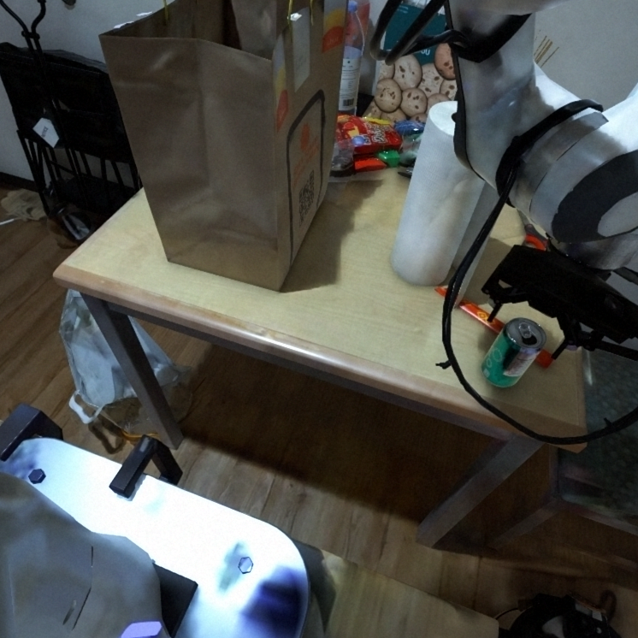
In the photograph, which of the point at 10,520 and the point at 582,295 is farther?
the point at 582,295

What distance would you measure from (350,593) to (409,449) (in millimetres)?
983

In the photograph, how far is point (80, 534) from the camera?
0.304 metres

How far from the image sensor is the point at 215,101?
0.548 m

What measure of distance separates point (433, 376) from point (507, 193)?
1.191ft

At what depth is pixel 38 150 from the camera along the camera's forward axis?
174.8 centimetres

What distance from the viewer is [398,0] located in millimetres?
173

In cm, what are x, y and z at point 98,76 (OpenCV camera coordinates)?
(-64.3, -70.9, 127.0)

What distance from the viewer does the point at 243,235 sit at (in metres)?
0.679

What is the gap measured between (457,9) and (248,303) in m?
0.533

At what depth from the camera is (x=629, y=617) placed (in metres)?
1.141

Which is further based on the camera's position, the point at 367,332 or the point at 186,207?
the point at 367,332

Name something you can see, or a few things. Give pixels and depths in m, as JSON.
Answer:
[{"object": "beverage can", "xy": [522, 347], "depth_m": 0.587}, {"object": "paper bag", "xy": [248, 161], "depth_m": 0.581}, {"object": "folded cart", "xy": [42, 85], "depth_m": 1.321}, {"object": "wooden chair", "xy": [543, 508], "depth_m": 0.957}]

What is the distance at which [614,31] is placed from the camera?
0.994 metres

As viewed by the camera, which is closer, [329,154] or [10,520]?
[10,520]

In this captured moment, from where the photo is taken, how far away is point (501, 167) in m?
0.375

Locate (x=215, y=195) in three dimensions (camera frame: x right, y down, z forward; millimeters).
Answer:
(-152, -181, 639)

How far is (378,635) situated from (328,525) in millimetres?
848
